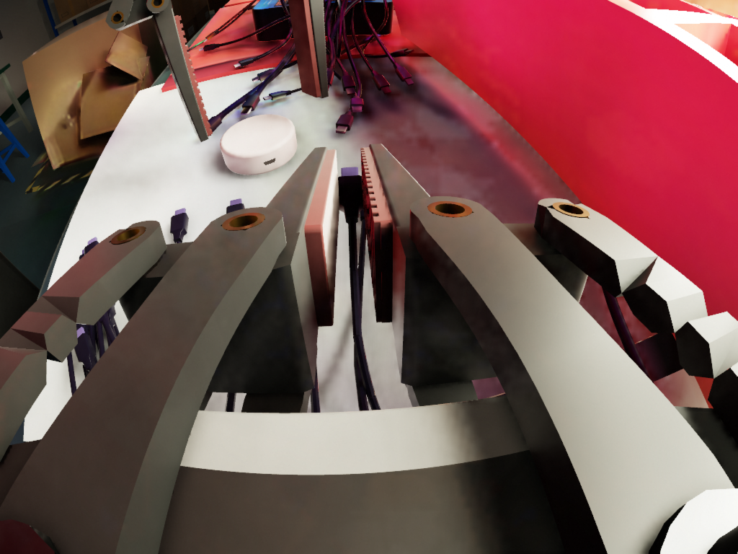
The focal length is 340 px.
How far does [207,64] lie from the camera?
1.004 ft

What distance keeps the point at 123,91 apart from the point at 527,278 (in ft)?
5.990

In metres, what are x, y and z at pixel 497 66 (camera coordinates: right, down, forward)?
(0.082, -0.134, 0.181)

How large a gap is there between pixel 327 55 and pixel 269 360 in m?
0.299

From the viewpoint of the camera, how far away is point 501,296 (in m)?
0.027

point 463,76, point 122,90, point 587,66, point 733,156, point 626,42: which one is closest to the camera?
point 733,156

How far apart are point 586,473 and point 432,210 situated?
36 millimetres

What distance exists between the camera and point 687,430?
0.014m

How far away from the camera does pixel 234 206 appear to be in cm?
17.4

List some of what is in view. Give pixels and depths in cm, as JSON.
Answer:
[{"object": "white disc", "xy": [264, 154], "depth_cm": 18.5}, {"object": "black cord", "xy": [354, 267], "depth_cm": 10.9}]

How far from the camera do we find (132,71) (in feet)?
3.493

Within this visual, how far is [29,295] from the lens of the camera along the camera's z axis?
1.028 ft

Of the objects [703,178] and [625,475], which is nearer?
[625,475]

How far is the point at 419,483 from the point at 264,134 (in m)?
0.213

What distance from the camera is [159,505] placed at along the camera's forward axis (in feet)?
0.048

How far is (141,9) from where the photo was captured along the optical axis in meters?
0.097

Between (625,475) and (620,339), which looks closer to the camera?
(625,475)

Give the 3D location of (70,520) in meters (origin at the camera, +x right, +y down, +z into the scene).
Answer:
(-0.016, 0.013, 0.010)
